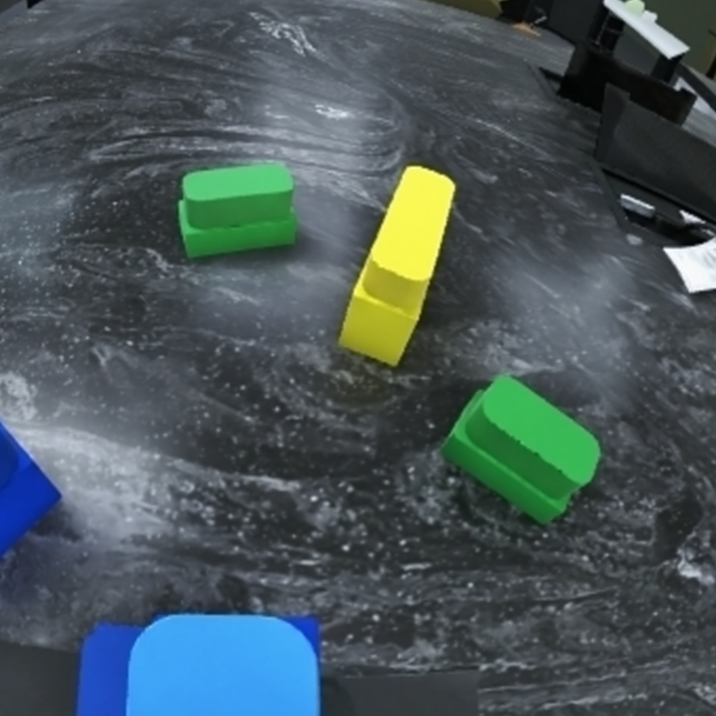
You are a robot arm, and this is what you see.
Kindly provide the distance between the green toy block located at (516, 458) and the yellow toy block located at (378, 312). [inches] 3.5
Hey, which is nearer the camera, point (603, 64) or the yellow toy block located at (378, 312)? yellow toy block located at (378, 312)
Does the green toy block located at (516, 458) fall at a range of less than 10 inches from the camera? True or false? true
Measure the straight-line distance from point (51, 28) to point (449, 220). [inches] 21.9
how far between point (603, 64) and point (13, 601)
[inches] 29.3
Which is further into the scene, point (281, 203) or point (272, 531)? point (281, 203)
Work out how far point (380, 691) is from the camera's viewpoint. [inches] 6.6
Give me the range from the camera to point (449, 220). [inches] 13.5
